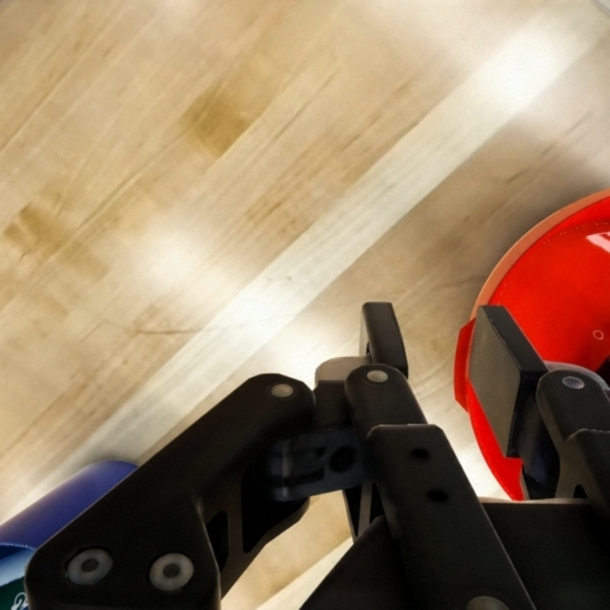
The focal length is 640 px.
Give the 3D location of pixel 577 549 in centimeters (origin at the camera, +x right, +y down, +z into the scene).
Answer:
(3.7, 3.3, 8.6)

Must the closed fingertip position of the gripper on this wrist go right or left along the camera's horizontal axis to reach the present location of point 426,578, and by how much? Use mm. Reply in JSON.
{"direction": "left", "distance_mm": 19}

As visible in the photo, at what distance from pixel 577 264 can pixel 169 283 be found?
19.1cm

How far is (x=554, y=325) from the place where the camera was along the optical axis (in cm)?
28.9

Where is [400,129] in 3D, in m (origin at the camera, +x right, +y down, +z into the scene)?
(0.043, -0.079, 0.286)

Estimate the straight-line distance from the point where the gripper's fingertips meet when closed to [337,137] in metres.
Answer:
0.150

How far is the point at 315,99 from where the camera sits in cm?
28.9

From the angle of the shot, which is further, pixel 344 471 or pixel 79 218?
pixel 79 218

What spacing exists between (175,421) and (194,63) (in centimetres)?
17.7

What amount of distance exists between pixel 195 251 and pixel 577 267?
17.7 centimetres

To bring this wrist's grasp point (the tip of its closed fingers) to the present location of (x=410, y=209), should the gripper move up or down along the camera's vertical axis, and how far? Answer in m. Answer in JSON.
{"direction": "up", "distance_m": 0.052}

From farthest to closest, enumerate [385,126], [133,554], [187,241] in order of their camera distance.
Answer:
1. [187,241]
2. [385,126]
3. [133,554]

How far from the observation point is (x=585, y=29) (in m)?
0.268

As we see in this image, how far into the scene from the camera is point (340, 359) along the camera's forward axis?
13.9cm

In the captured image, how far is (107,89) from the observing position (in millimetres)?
301

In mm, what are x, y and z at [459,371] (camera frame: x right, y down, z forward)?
(56, 24, 229)

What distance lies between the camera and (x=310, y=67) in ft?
0.939

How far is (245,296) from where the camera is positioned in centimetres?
31.3

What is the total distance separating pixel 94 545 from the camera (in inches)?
3.17

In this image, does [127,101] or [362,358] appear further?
[127,101]

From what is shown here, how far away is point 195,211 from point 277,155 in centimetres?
4.8

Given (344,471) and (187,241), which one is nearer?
(344,471)

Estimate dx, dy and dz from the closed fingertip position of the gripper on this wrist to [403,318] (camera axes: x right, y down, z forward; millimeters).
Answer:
(14, -2, 136)

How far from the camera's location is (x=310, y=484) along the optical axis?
0.120 m

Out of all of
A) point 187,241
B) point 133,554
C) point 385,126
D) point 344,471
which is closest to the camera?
point 133,554

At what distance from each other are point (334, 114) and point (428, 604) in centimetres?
24.9

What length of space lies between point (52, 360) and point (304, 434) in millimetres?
257
